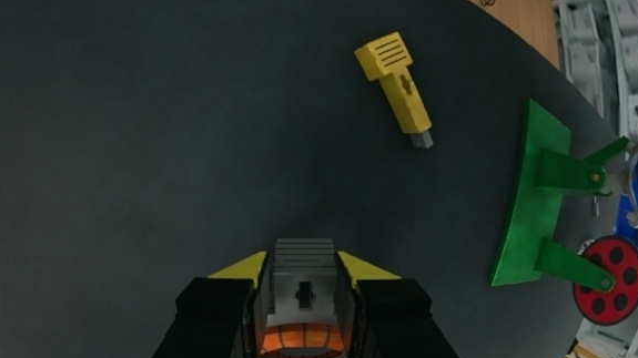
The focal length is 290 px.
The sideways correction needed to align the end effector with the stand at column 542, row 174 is 28 cm to the right.
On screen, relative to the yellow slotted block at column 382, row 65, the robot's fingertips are lower.
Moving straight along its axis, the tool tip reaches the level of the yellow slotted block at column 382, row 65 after 7 cm.
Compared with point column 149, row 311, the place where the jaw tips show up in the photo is higher.
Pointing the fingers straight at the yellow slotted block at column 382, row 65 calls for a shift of 5 cm to the right and 11 cm up.
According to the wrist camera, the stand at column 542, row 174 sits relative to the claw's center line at 4 cm up.
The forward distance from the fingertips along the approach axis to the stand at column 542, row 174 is 14 cm.
